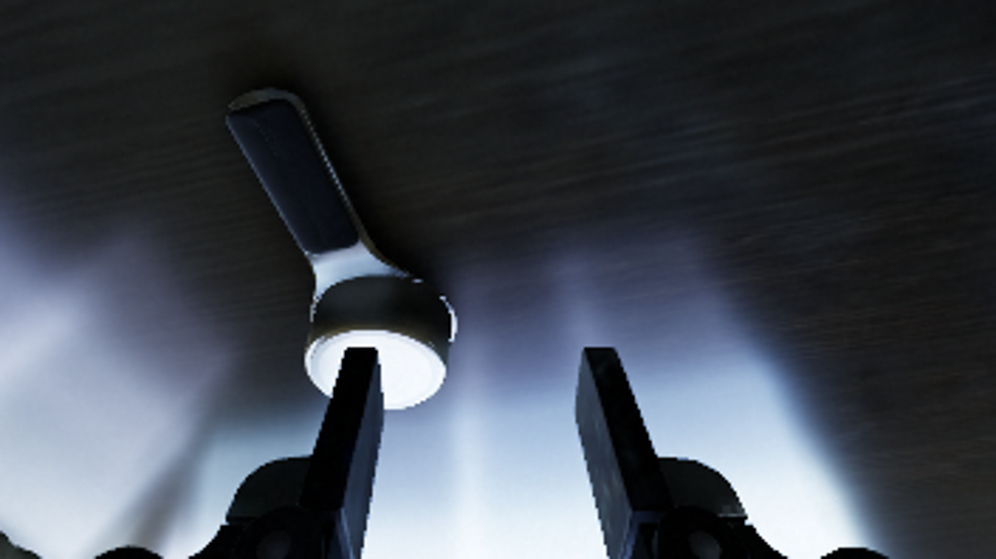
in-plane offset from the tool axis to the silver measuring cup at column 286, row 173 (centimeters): 6 to the left, 3 up
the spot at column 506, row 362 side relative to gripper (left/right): right
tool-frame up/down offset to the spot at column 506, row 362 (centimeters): 7 down
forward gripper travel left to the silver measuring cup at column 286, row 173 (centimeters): 6
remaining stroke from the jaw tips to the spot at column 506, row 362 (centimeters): 8
